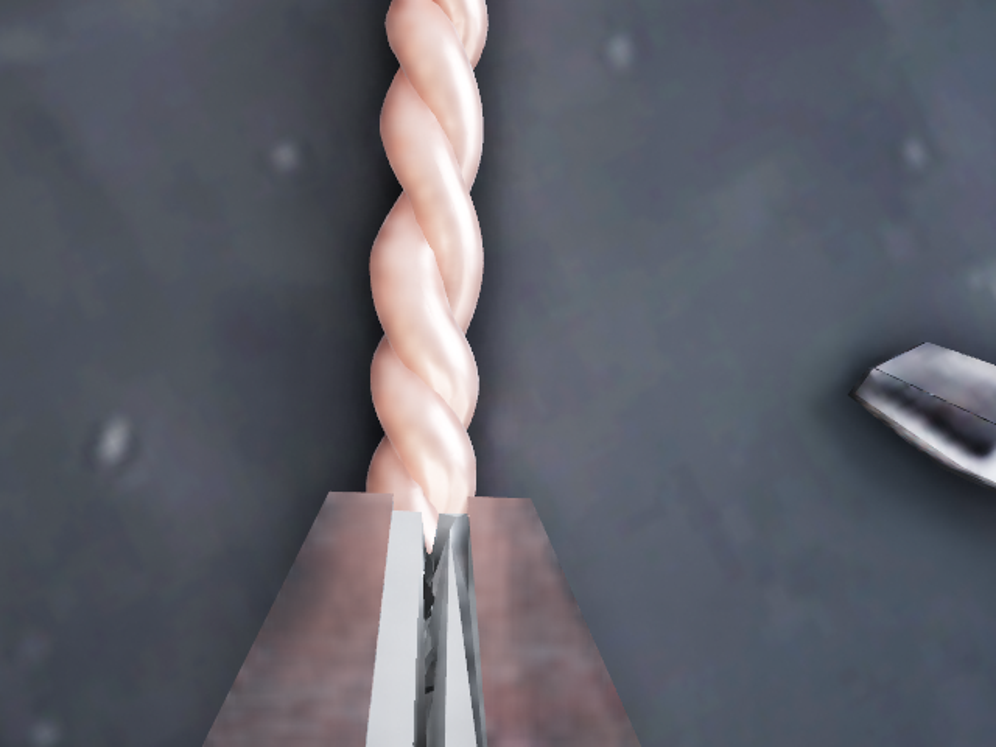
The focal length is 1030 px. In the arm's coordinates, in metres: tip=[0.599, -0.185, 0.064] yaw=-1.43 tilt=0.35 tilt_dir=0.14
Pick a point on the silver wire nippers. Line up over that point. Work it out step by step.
Silver wire nippers: at (932, 422)
Spot straight below the gripper: (425, 569)
Gap right in the picture ≈ 0.055 m
Gap up in the picture ≈ 0.017 m
Picture right, in the arm's axes = (cos(yaw), sin(yaw)) = (cos(-1.43), sin(-1.43)) = (0.140, -0.990)
Picture up, in the arm's axes = (-sin(yaw), cos(yaw)) = (0.990, 0.140)
Move = gap right × picture right + gap up × picture up = 0.055 × (0.140, -0.990) + 0.017 × (0.990, 0.140) = (0.025, -0.052) m
New position = tip + move = (0.599, -0.185) + (0.025, -0.052) = (0.624, -0.237) m
Distance to move = √(0.025² + (-0.052)²) = 0.058 m
Lined up before moving (within 0.02 m)? 0.058 ≥ 0.02, so no
